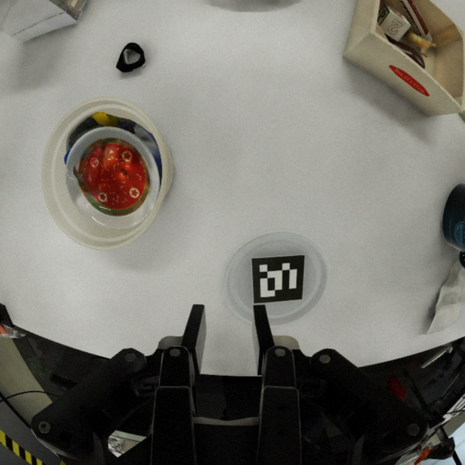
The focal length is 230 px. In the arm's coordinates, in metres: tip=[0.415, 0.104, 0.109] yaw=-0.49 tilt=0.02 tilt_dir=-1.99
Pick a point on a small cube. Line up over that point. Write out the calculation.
Small cube: at (383, 20)
Going straight down, the gripper lands at: (230, 252)
Error right in the image ≈ 0.161 m
Error up in the image ≈ 0.266 m
Image right, in the arm's axes = (cos(yaw), sin(yaw)) = (cos(-0.49), sin(-0.49)) = (0.882, -0.471)
Image up, in the arm's axes = (-sin(yaw), cos(yaw)) = (0.471, 0.882)
Move = error right · image right + error up · image up = 0.161 · (0.882, -0.471) + 0.266 · (0.471, 0.882) = (0.267, 0.159) m
Target = tip + move = (0.415, 0.104) + (0.267, 0.159) = (0.682, 0.263) m
Distance to move = √(0.267² + 0.159²) = 0.311 m
Lined up to begin with (within 0.02 m)? 0.311 ≥ 0.02, so no
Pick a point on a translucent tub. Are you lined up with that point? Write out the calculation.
Translucent tub: at (83, 235)
Going straight down, the gripper lands at: (230, 252)
Error right in the image ≈ -0.122 m
Error up in the image ≈ 0.037 m
Image right, in the arm's axes = (cos(yaw), sin(yaw)) = (cos(-0.49), sin(-0.49)) = (0.882, -0.471)
Image up, in the arm's axes = (-sin(yaw), cos(yaw)) = (0.471, 0.882)
Move = error right · image right + error up · image up = -0.122 · (0.882, -0.471) + 0.037 · (0.471, 0.882) = (-0.090, 0.090) m
Target = tip + move = (0.415, 0.104) + (-0.090, 0.090) = (0.325, 0.194) m
Distance to move = √((-0.090)² + 0.090²) = 0.127 m
Lined up (within 0.02 m)? 0.127 ≥ 0.02, so no
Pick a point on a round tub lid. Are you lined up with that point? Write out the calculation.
Round tub lid: at (284, 289)
Going straight down, the gripper lands at: (230, 252)
Error right in the image ≈ 0.058 m
Error up in the image ≈ -0.041 m
Image right, in the arm's axes = (cos(yaw), sin(yaw)) = (cos(-0.49), sin(-0.49)) = (0.882, -0.471)
Image up, in the arm's axes = (-sin(yaw), cos(yaw)) = (0.471, 0.882)
Move = error right · image right + error up · image up = 0.058 · (0.882, -0.471) + (-0.041) · (0.471, 0.882) = (0.032, -0.063) m
Target = tip + move = (0.415, 0.104) + (0.032, -0.063) = (0.447, 0.041) m
Distance to move = √(0.032² + (-0.063)²) = 0.071 m
Lined up (within 0.02 m)? 0.071 ≥ 0.02, so no
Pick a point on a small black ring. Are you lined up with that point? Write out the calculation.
Small black ring: at (123, 62)
Going straight down, the gripper lands at: (230, 252)
Error right in the image ≈ -0.107 m
Error up in the image ≈ 0.199 m
Image right, in the arm's axes = (cos(yaw), sin(yaw)) = (cos(-0.49), sin(-0.49)) = (0.882, -0.471)
Image up, in the arm's axes = (-sin(yaw), cos(yaw)) = (0.471, 0.882)
Move = error right · image right + error up · image up = -0.107 · (0.882, -0.471) + 0.199 · (0.471, 0.882) = (-0.001, 0.226) m
Target = tip + move = (0.415, 0.104) + (-0.001, 0.226) = (0.414, 0.330) m
Distance to move = √((-0.001)² + 0.226²) = 0.226 m
Lined up (within 0.02 m)? 0.226 ≥ 0.02, so no
